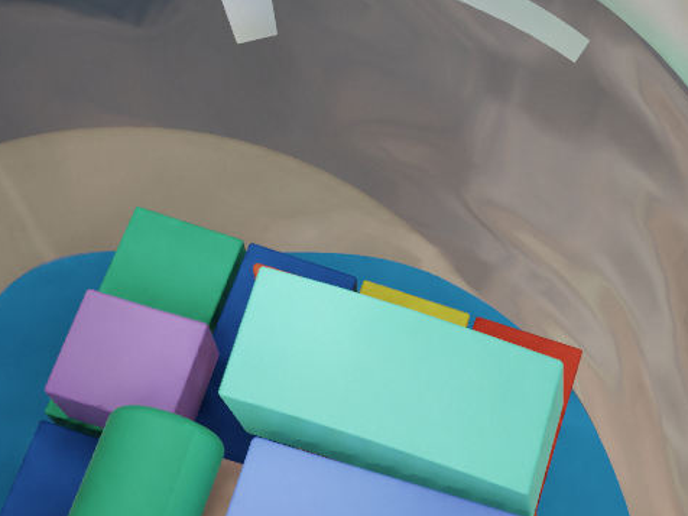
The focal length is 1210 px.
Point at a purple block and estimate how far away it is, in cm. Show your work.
Pixel: (93, 366)
Edges: (62, 347), (205, 390)
Span in the image = √((205 − 62)² + (390 − 347)²) = 149 px
Real span ≈ 4.4 cm
Depth = focal length × real span ÷ span in the image = 1210 × 4.4 ÷ 149 = 35.7 cm
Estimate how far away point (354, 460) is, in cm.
33.1
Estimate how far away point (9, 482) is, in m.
0.444
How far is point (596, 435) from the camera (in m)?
0.469
